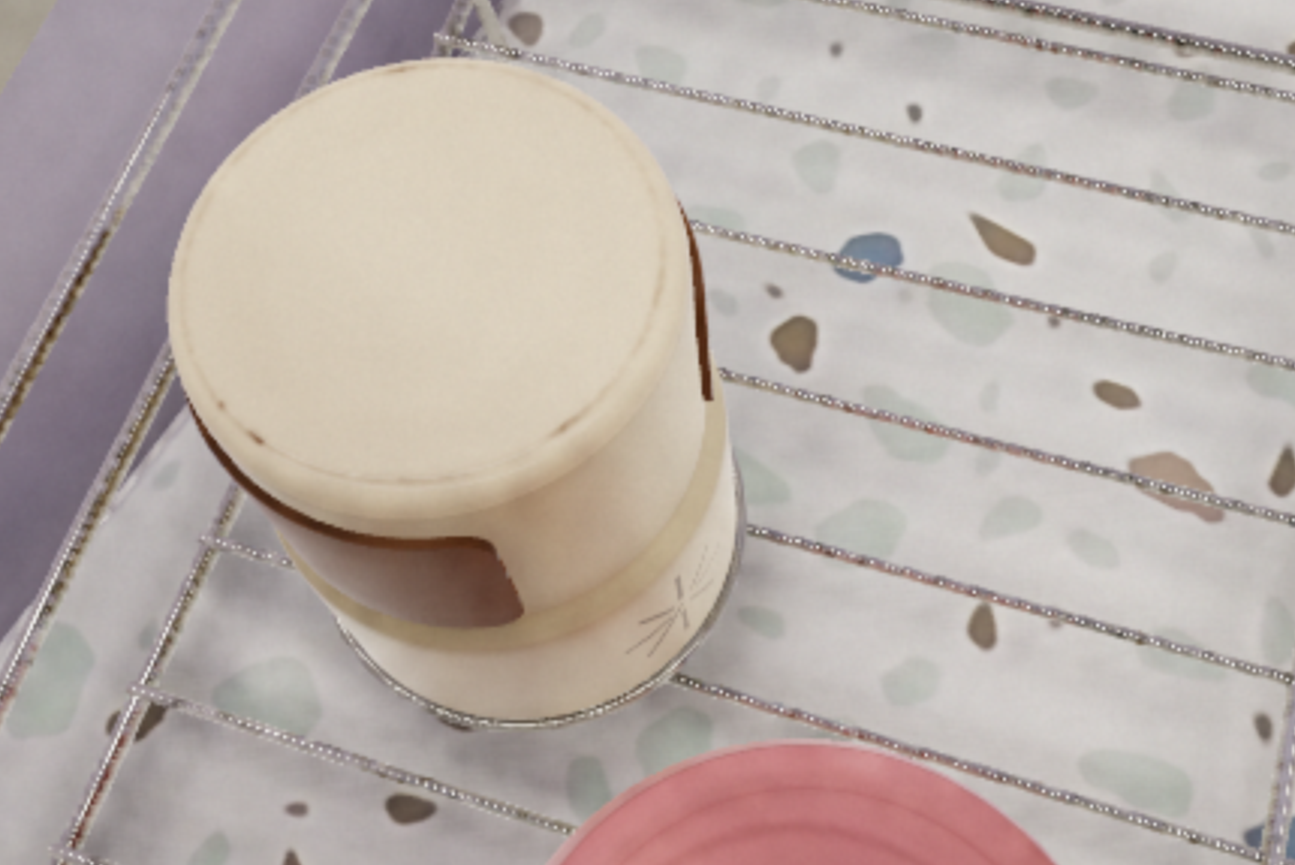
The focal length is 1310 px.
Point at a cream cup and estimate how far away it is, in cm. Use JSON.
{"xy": [531, 354], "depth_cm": 15.3}
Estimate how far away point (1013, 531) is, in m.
0.262
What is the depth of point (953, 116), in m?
0.298
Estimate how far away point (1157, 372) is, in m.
0.273
